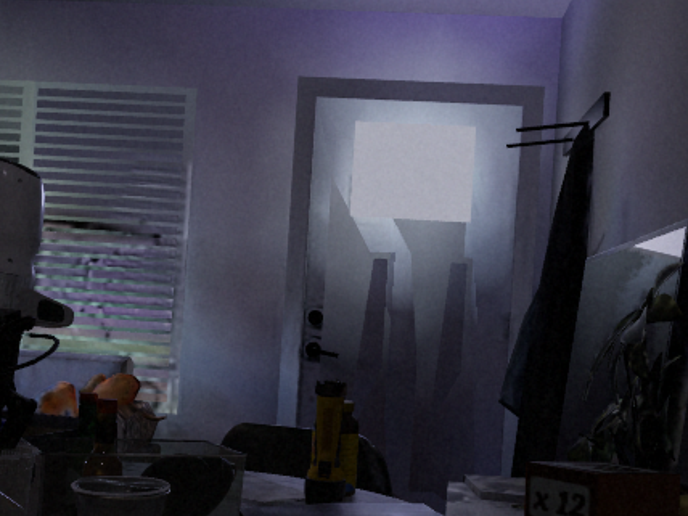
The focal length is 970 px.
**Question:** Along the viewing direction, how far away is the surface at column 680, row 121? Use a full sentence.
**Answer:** The surface at column 680, row 121 is at a depth of 2.36 meters.

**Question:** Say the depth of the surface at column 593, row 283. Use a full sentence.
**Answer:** Looking through the camera, the surface at column 593, row 283 is about 2.19 meters away.

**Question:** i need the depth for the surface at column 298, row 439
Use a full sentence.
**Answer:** Looking through the camera, the surface at column 298, row 439 is about 2.12 meters away.

